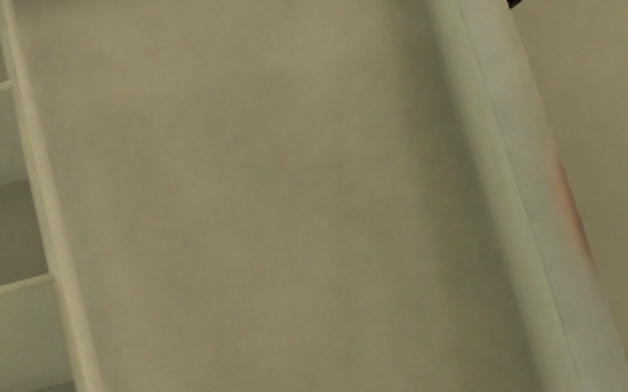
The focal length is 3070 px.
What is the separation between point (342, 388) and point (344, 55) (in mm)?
76

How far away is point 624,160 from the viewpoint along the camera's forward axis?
87.3 centimetres

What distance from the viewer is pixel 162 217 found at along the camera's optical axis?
0.652 m

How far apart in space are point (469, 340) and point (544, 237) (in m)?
0.059

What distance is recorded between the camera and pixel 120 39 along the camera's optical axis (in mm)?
668

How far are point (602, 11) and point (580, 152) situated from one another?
45 millimetres

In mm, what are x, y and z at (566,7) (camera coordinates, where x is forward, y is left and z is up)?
(893, -73, 55)

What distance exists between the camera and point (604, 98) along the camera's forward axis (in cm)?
88.1

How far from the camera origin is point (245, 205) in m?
0.651

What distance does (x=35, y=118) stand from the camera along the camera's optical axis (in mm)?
645

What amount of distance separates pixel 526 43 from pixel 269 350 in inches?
10.67

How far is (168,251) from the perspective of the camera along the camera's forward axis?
64.9 centimetres

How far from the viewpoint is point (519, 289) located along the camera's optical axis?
0.628 meters

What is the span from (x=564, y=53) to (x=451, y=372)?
268 millimetres

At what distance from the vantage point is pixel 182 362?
639 mm

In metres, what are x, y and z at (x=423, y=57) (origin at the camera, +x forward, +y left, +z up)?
(0.661, -0.023, 0.030)

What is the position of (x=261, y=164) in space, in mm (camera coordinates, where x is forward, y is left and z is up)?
(655, 11, 7)

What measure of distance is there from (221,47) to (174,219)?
0.135 feet
